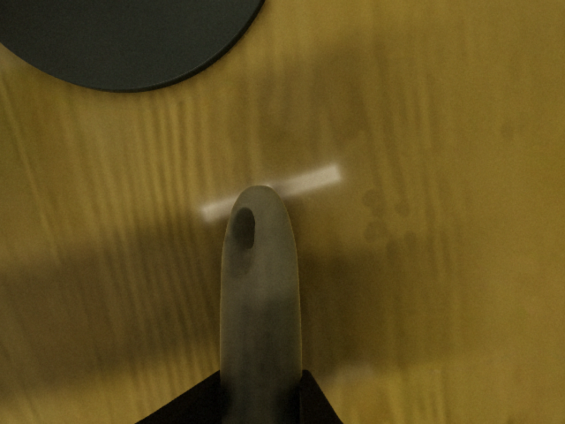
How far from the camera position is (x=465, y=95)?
0.096 m

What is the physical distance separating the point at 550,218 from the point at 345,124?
0.342 feet

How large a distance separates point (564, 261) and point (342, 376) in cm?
12.0

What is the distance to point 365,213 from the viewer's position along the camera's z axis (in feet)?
0.348

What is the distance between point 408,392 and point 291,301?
0.101 m

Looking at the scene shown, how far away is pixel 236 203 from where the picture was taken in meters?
0.075

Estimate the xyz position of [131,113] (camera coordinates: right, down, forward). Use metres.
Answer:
(-0.066, -0.044, 0.110)

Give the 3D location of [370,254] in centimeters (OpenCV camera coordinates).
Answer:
(4.2, 2.0, 10.8)

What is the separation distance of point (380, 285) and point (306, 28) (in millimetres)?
119

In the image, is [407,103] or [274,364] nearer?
[274,364]

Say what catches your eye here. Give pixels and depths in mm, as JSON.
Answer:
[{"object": "whisk", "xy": [266, 312], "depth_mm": 65}]

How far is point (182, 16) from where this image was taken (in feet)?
0.325

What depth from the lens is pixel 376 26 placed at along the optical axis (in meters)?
0.096

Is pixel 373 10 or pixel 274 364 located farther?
pixel 373 10

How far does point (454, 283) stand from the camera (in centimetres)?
10.6

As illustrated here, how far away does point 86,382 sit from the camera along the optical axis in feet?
0.423

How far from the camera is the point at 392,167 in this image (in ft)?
0.336
